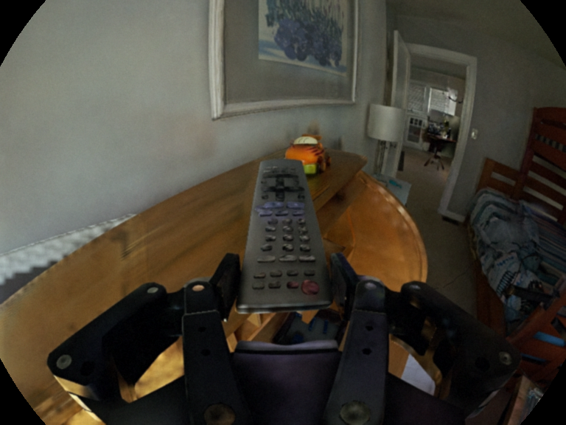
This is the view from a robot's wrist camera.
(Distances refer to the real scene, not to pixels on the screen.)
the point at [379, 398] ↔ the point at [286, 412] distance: 2 cm.
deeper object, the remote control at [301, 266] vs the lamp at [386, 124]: The lamp.
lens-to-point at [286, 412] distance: 3 cm.
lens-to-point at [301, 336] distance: 54 cm.
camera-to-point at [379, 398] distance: 3 cm.
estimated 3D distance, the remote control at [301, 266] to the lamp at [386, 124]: 144 cm.
